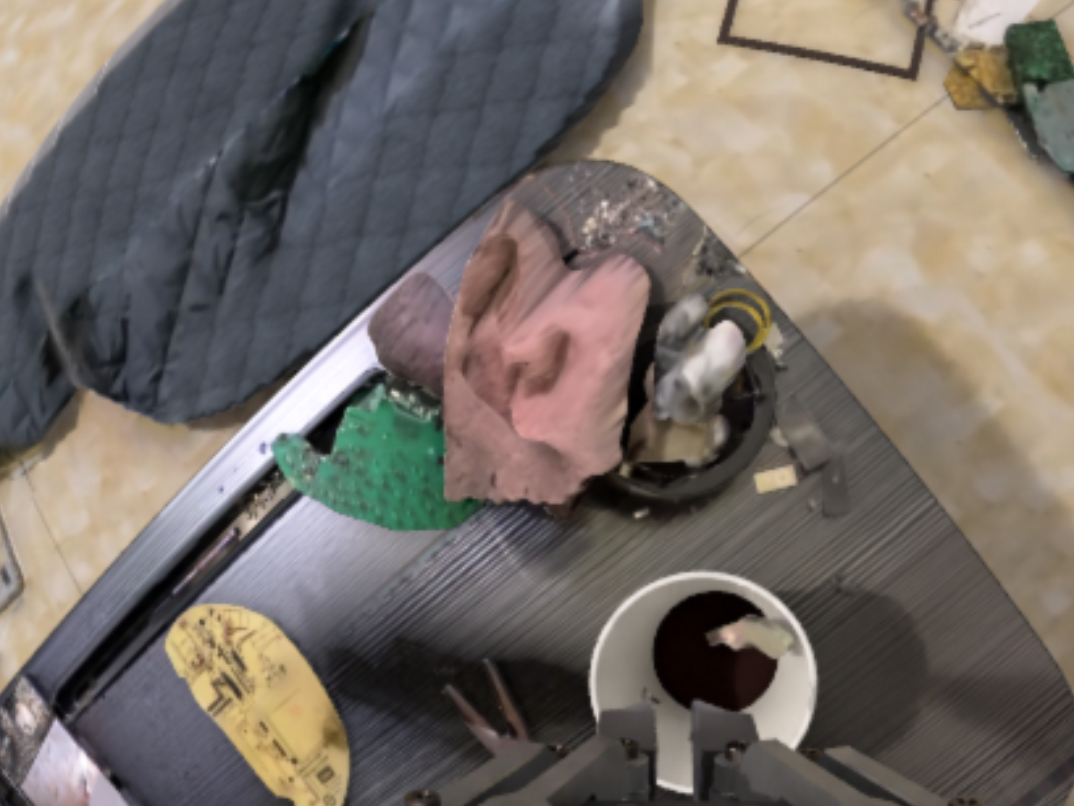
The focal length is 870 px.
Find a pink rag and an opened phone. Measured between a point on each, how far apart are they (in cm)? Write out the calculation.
Pink rag: at (550, 413), depth ≈ 35.3 cm
Opened phone: at (90, 799), depth ≈ 43.4 cm
Gap in the image plane ≈ 35.3 cm
Depth gap = 43.4 - 35.3 = 8.1 cm
Total distance = √(gap in the image plane² + depth gap²) = √(35.3² + 8.1²) = 36.2 cm
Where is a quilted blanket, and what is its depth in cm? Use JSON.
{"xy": [229, 232], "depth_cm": 67.2}
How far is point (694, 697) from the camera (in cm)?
36.9
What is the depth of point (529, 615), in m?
0.393
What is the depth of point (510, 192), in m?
0.399
